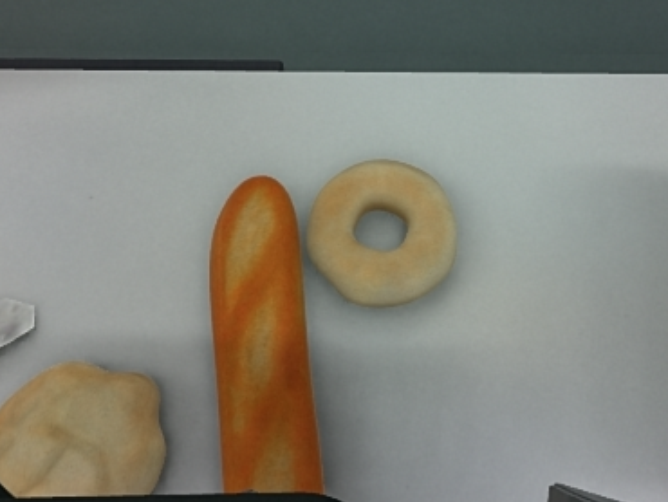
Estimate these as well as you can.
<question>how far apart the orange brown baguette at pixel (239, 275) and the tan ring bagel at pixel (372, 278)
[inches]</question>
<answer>3.4 inches.</answer>
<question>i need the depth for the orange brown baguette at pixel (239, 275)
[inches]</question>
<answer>14.9 inches.</answer>
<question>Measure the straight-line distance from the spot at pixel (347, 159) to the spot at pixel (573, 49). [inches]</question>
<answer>48.7 inches.</answer>
